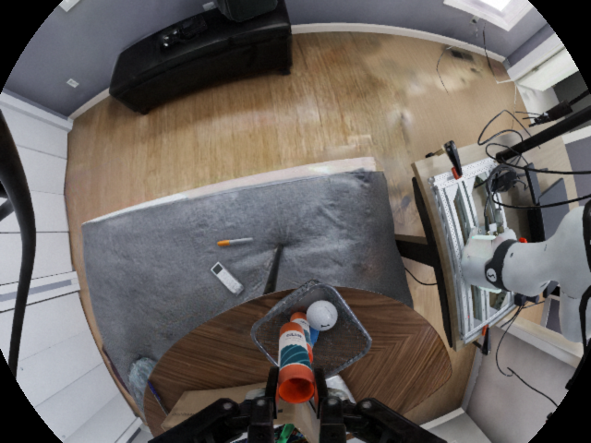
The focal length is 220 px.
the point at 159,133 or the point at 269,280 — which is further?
the point at 159,133

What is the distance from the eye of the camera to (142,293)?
796 millimetres

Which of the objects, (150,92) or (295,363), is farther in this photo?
(150,92)

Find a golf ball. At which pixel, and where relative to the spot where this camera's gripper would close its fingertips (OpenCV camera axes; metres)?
(315, 317), offset (0.025, 0.007, 0.129)

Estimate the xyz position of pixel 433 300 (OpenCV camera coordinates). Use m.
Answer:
(0.930, 0.532, 1.227)

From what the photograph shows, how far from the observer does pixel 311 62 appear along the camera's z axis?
1277 mm

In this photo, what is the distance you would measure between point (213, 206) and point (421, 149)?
1.294 meters

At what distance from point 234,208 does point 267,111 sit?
31.68 inches

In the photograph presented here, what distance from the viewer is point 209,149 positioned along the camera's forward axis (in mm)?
1288

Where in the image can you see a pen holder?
[283,306]

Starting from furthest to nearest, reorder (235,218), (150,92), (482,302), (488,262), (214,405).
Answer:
(150,92) > (235,218) > (482,302) > (488,262) > (214,405)

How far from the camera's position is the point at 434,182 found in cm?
48.2

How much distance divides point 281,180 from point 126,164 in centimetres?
134.4

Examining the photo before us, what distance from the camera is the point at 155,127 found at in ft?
4.284

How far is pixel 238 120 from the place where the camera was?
1.285m

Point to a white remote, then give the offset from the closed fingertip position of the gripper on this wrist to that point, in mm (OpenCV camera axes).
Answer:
(226, 276), offset (-258, 89, 646)

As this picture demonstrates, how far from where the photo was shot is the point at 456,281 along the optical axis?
1.587 feet

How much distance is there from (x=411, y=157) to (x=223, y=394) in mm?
1476

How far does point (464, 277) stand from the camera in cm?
45.6

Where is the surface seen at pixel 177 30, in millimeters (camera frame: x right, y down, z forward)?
(-703, -1139, 838)
